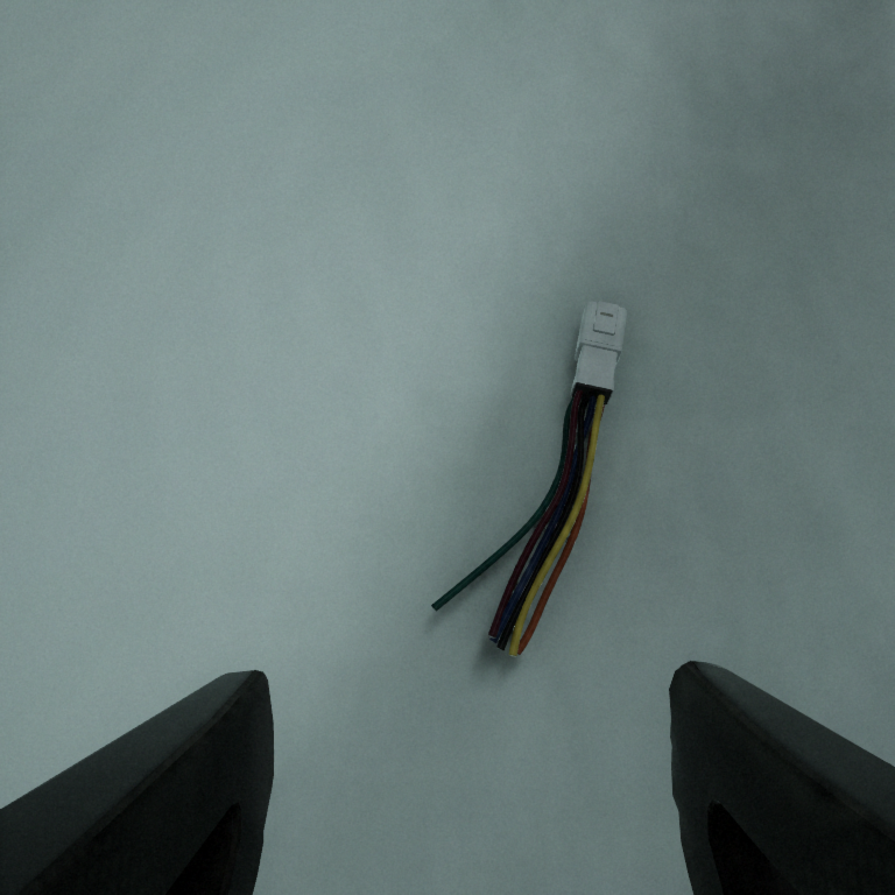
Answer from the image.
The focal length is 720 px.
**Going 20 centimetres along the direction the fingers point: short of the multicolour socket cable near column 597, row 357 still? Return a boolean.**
false

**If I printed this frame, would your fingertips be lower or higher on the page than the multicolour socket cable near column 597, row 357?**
In the frame, the fingertips appear lower than the multicolour socket cable near column 597, row 357.

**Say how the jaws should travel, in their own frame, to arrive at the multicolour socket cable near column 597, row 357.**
It's 0.034 metres right, 0.018 metres up and 0.104 metres forward in the gripper's frame.

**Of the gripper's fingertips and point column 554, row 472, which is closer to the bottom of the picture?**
The gripper's fingertips are nearer the bottom of the picture than point column 554, row 472.

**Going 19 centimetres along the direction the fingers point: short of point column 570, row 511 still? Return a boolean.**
false

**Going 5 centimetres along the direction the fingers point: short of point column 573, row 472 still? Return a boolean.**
true

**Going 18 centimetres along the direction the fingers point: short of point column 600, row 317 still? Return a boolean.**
false

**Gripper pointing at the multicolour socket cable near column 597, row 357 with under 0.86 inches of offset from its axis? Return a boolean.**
false

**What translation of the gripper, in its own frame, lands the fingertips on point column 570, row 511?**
In the end effector's own frame, reaching point column 570, row 511 takes a move of 0.025 metres right, 0.012 metres down and 0.079 metres forward.

